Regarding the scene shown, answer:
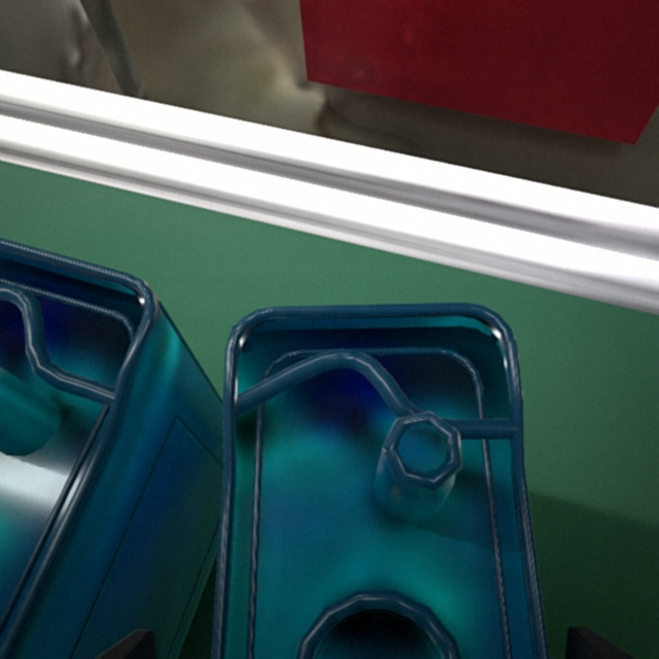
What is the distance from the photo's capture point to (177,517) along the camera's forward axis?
15.0 cm

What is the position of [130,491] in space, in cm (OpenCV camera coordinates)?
(-3.7, 3.0, 11.9)

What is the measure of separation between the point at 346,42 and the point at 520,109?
0.36 m

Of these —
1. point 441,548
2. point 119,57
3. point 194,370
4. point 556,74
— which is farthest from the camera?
point 556,74

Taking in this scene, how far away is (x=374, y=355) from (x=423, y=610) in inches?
1.68

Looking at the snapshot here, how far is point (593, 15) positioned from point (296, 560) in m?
1.14

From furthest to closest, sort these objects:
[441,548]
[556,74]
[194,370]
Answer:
[556,74] → [194,370] → [441,548]

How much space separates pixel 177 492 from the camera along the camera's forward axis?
14.6 centimetres

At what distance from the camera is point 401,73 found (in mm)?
1233

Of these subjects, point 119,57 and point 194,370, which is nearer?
point 194,370

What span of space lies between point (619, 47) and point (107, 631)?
1182mm

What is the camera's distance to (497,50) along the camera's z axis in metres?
1.12

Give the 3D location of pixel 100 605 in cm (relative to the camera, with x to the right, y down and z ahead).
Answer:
(-4.3, 5.2, 12.0)

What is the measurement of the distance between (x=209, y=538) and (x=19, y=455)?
3.36 inches

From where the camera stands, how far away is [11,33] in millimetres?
606

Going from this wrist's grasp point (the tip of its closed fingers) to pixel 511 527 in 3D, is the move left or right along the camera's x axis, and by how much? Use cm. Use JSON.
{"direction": "right", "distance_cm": 2.4}

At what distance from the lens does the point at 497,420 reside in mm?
101

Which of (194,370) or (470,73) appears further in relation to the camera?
(470,73)

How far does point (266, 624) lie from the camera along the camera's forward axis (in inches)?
3.82

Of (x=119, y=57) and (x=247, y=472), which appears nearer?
(x=247, y=472)

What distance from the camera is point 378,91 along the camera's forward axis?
1291 mm

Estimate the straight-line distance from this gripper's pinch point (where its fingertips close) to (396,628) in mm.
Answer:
8

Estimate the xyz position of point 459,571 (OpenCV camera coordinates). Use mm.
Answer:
(20, 38, 99)

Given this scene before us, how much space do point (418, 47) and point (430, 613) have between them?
1.22m

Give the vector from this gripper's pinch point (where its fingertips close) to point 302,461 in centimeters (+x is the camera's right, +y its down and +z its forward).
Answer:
(-1.0, -3.2, 0.2)

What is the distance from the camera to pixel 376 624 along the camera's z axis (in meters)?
0.11
